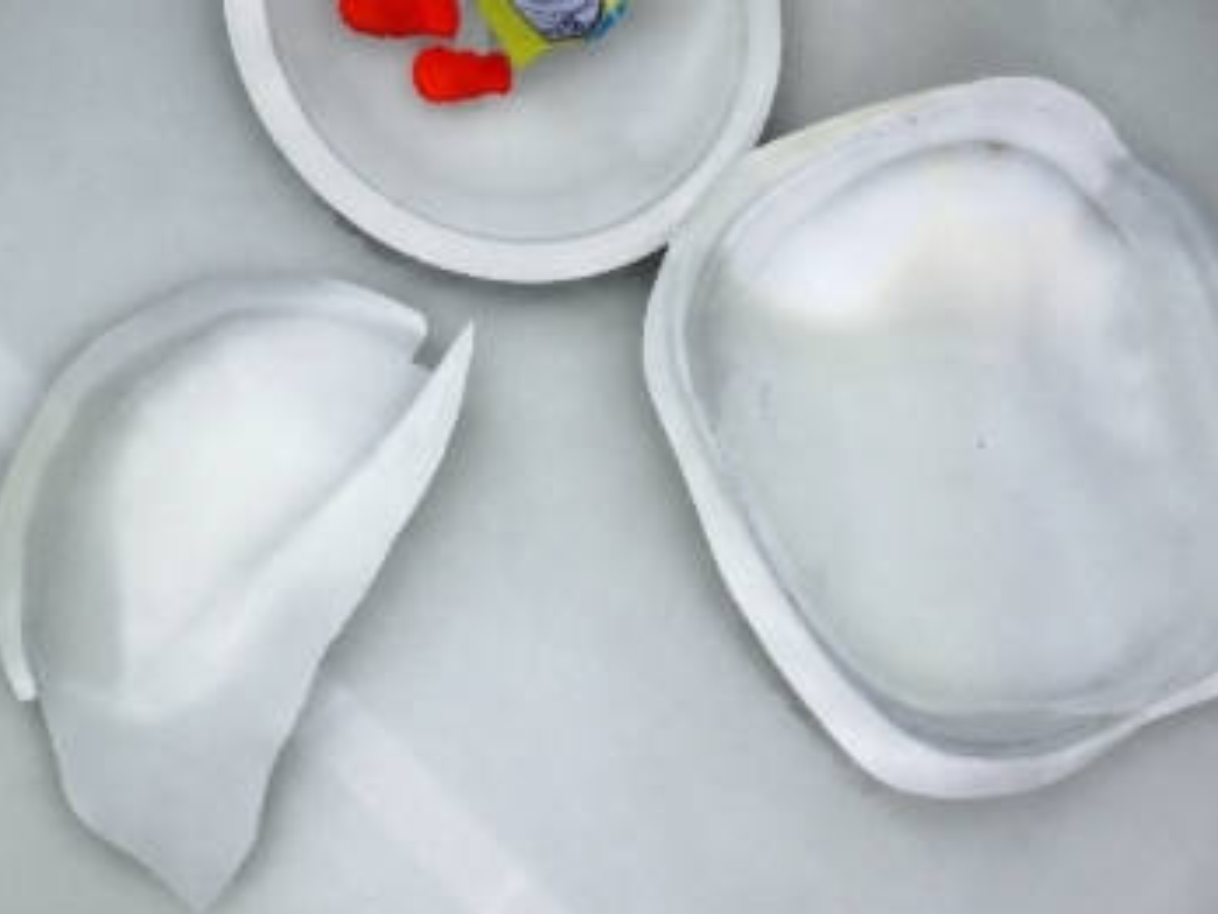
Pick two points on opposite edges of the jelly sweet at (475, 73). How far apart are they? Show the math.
Real span ≈ 2.7 cm
Opposite edges: (413, 73), (510, 73)
Apparent span = 510 - 413 = 97 px
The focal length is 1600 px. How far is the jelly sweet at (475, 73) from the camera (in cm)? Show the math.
Distance = focal length × real span / apparent span = 1600 × 2.7 / 97 = 44.5 cm
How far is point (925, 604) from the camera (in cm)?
46.6
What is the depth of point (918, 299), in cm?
45.8
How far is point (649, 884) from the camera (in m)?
0.448
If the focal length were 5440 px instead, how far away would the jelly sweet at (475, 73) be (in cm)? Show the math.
Distance = focal length × real span / apparent span = 5440 × 2.7 / 97 = 151.4 cm
